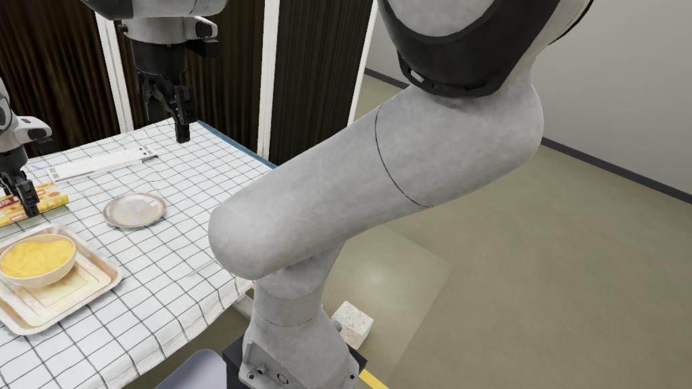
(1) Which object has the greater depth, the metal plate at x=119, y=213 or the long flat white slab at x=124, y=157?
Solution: the long flat white slab
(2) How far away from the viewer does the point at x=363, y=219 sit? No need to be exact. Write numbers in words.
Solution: thirty-five centimetres
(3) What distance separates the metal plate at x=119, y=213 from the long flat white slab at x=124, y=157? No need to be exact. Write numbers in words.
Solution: twenty-four centimetres
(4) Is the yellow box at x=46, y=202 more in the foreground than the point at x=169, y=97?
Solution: no
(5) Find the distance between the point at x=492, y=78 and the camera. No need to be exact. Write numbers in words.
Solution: twenty centimetres
